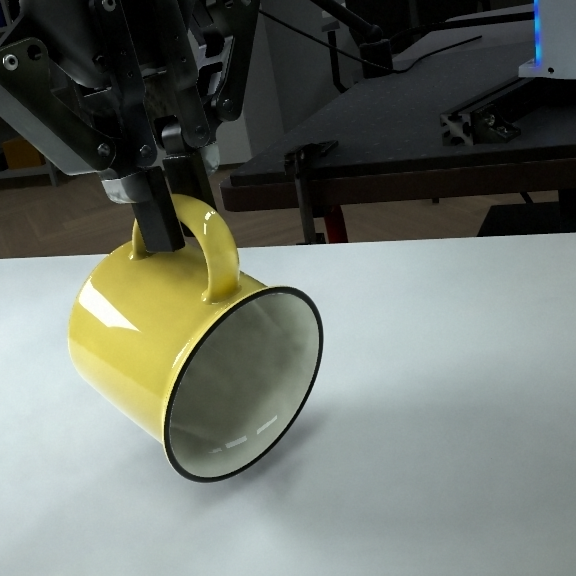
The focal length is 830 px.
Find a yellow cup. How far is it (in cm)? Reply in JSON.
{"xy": [163, 340], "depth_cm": 34.7}
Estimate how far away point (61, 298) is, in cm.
71.8
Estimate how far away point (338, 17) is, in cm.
117.6
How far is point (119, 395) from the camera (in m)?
0.37
